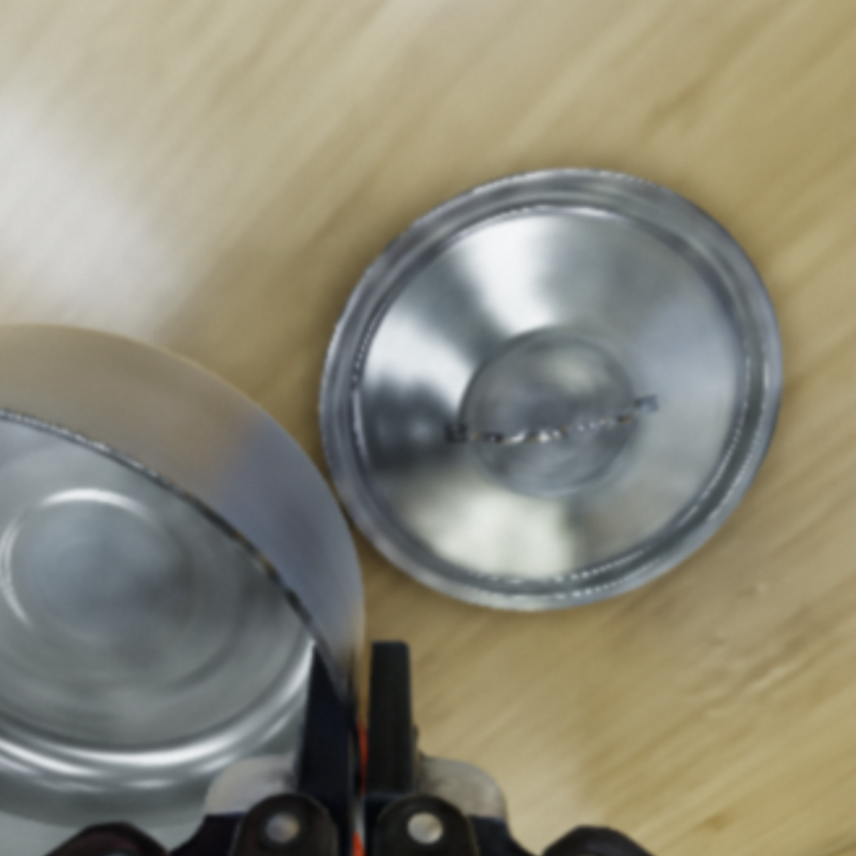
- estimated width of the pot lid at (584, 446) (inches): 4.7
